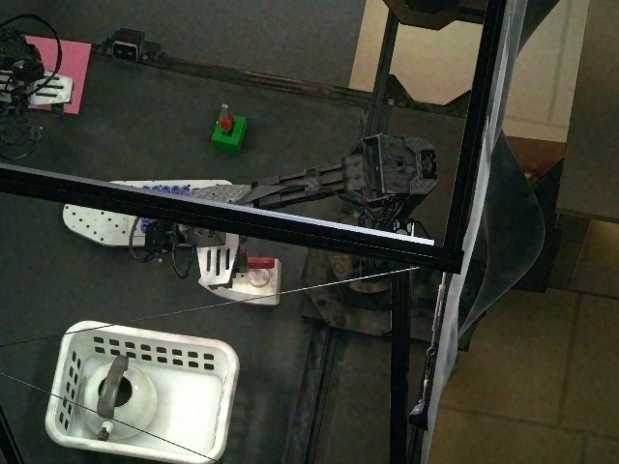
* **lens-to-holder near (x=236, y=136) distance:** 12.4 feet
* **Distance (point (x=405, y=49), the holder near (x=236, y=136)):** 3.3 feet
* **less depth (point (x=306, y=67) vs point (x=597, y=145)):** point (x=597, y=145)
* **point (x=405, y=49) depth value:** 15.5 feet
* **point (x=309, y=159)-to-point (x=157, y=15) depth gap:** 3.1 feet
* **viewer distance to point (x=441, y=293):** 9.6 feet
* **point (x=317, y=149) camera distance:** 12.6 feet
